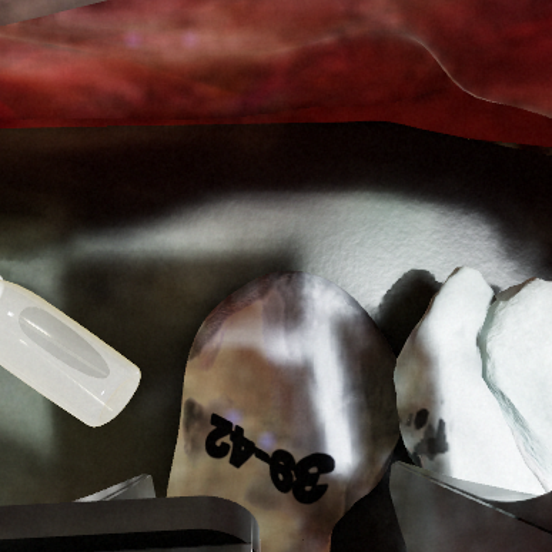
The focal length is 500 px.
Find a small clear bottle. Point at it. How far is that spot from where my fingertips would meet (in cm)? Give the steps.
Where the fingertips would meet: at (272, 479), depth ≈ 15.6 cm
Small clear bottle: at (49, 360), depth ≈ 18.3 cm
Forward = object depth − fingertip depth = 18.3 − 15.6 = 2.7 cm
Right of the fingertips ≈ -8.3 cm
Down from the fingertips ≈ -3.2 cm
Distance = √(forward² + right² + down²) = √(2.7² + (-8.3)² + (-3.2)²) = 9.3 cm
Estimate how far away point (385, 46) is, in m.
0.189
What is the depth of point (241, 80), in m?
0.205
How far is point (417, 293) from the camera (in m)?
0.203
